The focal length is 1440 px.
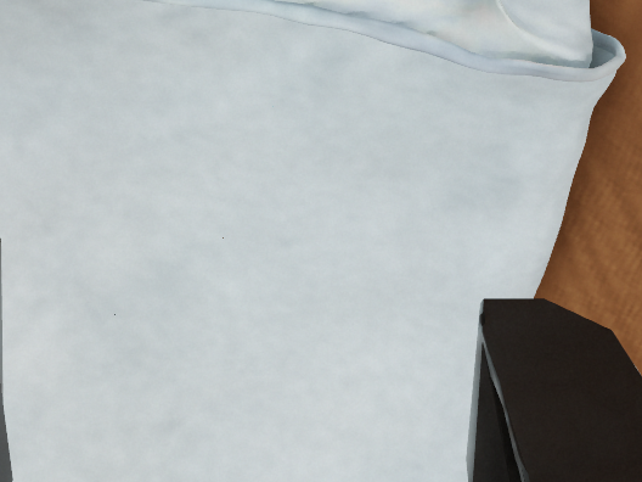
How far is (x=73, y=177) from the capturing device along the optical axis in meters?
0.203

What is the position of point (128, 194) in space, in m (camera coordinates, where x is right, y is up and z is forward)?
(-0.027, 0.007, 0.205)

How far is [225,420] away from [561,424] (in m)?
0.116

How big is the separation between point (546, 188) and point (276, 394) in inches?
2.16

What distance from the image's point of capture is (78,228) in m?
0.209

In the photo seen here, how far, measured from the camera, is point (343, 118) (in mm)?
194

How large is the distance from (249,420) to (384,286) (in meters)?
0.032

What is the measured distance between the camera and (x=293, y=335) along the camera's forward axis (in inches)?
8.60

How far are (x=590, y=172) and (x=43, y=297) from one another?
3.28 inches

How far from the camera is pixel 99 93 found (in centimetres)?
19.5

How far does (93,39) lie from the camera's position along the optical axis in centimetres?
18.9

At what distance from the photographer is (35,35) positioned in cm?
18.8

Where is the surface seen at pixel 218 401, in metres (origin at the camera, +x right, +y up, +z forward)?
(-0.016, -0.025, 0.226)

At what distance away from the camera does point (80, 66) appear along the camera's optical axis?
0.192 metres

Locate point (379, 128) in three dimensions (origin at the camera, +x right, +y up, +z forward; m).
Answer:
(0.008, 0.015, 0.195)

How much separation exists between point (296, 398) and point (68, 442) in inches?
1.41

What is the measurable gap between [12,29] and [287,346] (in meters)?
0.065

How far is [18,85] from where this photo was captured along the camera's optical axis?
19.4 cm
